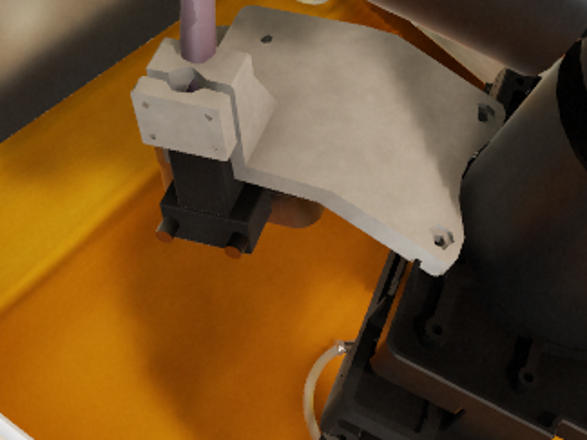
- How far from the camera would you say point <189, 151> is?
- 26.4 cm
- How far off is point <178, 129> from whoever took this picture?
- 26.0 cm
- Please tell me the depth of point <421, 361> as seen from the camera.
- 26.2 cm
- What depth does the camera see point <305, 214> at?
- 29.8 cm
